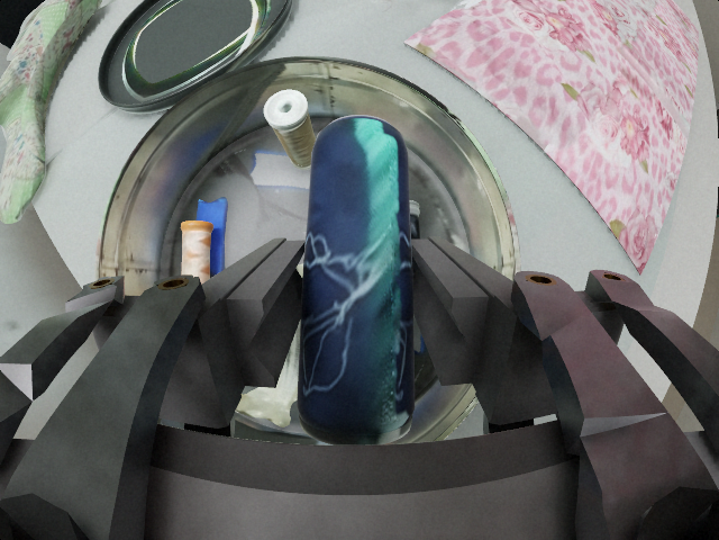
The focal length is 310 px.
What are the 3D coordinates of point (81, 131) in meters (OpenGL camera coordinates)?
(-0.253, 0.126, -0.180)

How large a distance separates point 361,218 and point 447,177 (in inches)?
3.67

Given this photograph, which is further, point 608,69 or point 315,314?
point 608,69

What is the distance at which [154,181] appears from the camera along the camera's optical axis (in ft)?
0.459

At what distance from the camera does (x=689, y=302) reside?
0.555ft

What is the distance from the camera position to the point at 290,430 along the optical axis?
16.2 cm

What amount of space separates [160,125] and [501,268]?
0.568 ft

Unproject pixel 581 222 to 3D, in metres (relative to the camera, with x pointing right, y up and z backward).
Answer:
(0.152, 0.033, -0.173)

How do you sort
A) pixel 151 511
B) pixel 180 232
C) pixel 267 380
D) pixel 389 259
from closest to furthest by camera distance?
pixel 151 511 → pixel 267 380 → pixel 389 259 → pixel 180 232

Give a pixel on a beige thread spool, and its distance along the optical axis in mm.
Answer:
(284, 125), 117 mm

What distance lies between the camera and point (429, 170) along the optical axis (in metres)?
0.171

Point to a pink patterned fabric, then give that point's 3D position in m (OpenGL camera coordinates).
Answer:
(615,134), at (0.210, 0.111, -0.175)

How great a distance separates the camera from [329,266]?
8.7cm

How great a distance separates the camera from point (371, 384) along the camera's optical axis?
8.2 cm

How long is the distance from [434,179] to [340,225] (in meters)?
0.104

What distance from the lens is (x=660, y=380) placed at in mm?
165

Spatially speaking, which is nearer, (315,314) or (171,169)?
(315,314)

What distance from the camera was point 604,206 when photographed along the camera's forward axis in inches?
6.74

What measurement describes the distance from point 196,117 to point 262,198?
61mm

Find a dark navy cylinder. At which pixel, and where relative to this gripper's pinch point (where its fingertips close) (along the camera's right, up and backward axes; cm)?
(351,357), offset (-0.1, -2.5, 3.0)
